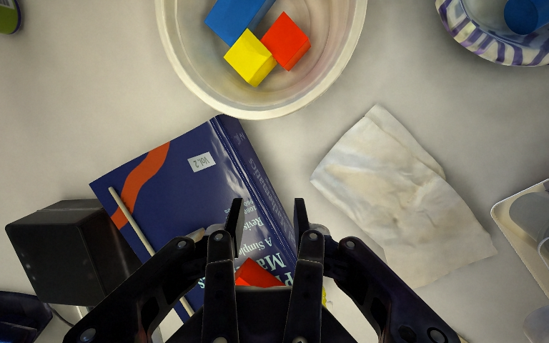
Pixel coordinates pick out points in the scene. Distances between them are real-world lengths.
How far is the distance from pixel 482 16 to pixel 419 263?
0.727ft

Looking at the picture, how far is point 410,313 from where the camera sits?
0.287 ft

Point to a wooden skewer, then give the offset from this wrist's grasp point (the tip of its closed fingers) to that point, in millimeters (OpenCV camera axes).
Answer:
(149, 246), offset (-140, 60, 98)

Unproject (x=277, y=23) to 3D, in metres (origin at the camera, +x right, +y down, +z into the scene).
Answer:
(0.002, -0.119, 0.188)

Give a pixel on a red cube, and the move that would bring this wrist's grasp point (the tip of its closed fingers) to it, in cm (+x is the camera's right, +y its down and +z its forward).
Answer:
(285,40), offset (1.3, -13.3, 1.7)

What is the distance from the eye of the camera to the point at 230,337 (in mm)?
76

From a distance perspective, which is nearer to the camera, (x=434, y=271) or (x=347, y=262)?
(x=347, y=262)

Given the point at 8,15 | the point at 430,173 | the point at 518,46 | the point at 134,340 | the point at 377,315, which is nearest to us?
the point at 134,340

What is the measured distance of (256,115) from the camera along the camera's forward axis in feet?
0.62

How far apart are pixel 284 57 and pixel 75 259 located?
0.32 m

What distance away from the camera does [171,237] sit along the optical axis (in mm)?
266

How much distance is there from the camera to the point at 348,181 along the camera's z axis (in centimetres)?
23.9

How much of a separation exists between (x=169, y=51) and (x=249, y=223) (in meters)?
0.17

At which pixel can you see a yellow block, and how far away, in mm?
(254,56), 195 mm

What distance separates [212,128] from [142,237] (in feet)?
0.51

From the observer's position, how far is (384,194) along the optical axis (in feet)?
0.77

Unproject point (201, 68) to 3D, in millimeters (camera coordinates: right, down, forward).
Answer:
(-64, -90, 205)

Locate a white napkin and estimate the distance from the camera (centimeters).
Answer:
[404,214], 23.6 centimeters

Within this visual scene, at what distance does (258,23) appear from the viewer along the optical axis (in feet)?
0.70

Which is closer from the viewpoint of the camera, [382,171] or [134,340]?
[134,340]

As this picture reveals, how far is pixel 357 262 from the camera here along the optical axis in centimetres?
11.2
